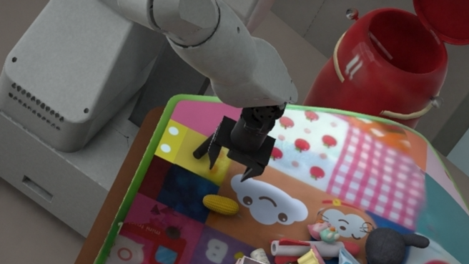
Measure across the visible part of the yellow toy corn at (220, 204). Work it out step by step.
Real size ≈ 6.7 cm
Edge pixels: (203, 198), (238, 210)
Size in the image = √((238 − 203)² + (210 − 198)²) = 37 px
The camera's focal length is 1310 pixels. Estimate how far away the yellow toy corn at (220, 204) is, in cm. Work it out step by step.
Distance = focal length × real size ÷ size in the image = 1310 × 6.7 ÷ 37 = 237.2 cm
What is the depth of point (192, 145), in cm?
248.3
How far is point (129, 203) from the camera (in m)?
2.343
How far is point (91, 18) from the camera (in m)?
2.671
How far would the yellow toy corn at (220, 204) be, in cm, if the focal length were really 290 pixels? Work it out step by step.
Distance = focal length × real size ÷ size in the image = 290 × 6.7 ÷ 37 = 52.5 cm
